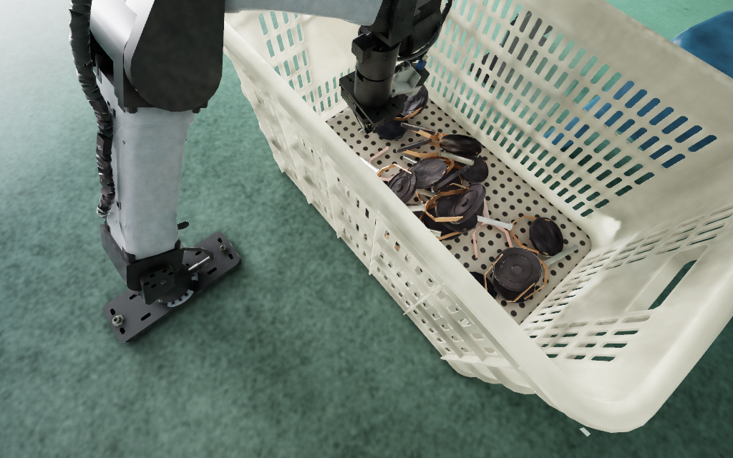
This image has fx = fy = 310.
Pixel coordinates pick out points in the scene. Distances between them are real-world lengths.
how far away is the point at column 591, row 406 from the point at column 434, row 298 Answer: I'd say 152 millimetres.
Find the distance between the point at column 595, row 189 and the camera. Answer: Looks like 474 millimetres.
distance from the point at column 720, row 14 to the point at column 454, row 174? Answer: 414 millimetres
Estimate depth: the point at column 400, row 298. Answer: Estimated at 469 millimetres.
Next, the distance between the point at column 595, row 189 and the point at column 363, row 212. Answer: About 375 millimetres.
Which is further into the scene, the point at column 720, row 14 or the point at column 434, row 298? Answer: I'd go with the point at column 720, row 14.
